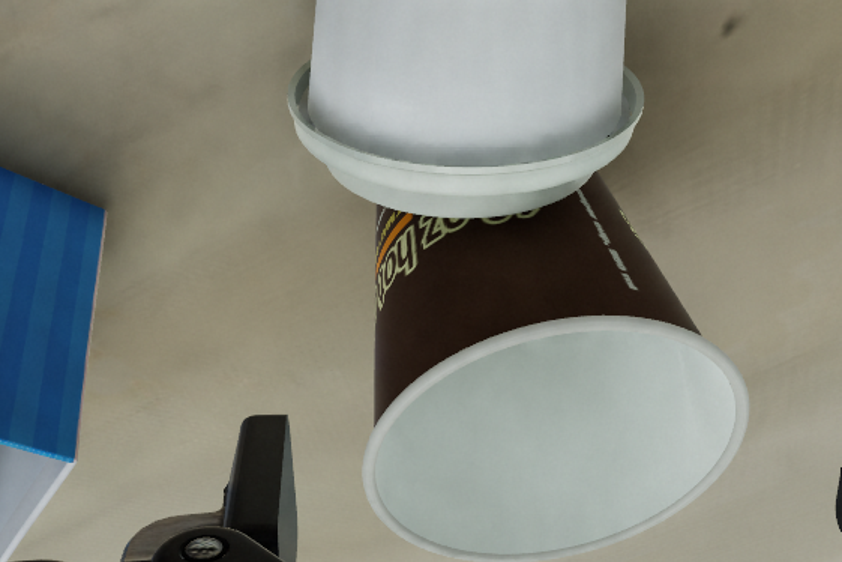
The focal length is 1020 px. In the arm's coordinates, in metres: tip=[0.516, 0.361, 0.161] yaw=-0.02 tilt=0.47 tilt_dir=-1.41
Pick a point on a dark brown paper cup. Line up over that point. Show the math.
Dark brown paper cup: at (548, 451)
Spot straight below the gripper: (483, 193)
Offset right in the image ≈ 0.024 m
Offset up in the image ≈ -0.091 m
Image right, in the arm's axes = (cos(yaw), sin(yaw)) = (cos(-0.02), sin(-0.02)) = (1.000, -0.020)
Image up, in the arm's axes = (-sin(yaw), cos(yaw)) = (0.020, 1.000)
Move = offset right × image right + offset up × image up = 0.024 × (1.000, -0.020) + (-0.091) × (0.020, 1.000) = (0.022, -0.091) m
Target = tip + move = (0.516, 0.361) + (0.022, -0.091) = (0.538, 0.270) m
Length of the move = √(0.022² + (-0.091)²) = 0.094 m
Lined up before the move (within 0.02 m)? 0.094 ≥ 0.02, so no
